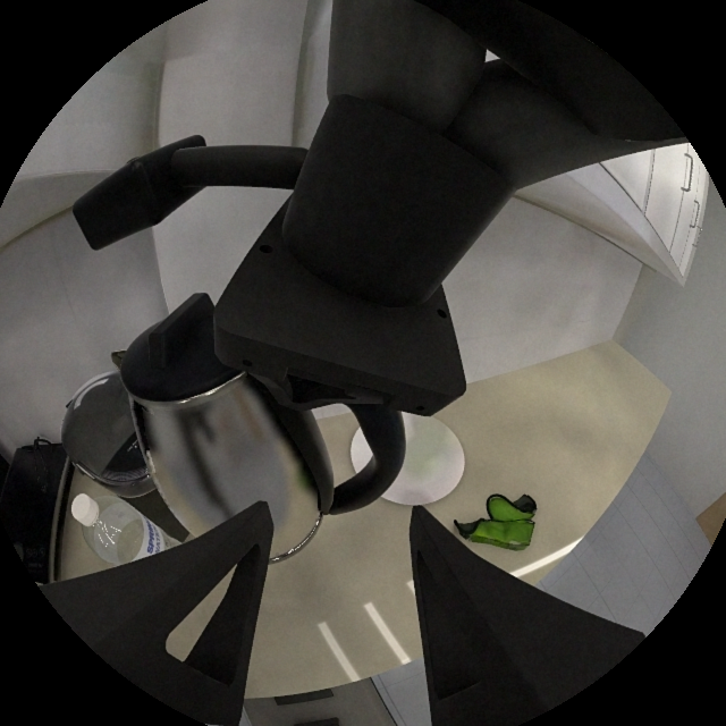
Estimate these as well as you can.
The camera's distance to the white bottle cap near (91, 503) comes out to 15.1 cm.
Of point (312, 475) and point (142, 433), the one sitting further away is point (312, 475).
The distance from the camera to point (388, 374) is 6.0 cm.
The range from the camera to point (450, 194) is 4.6 cm.
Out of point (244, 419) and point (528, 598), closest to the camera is point (528, 598).
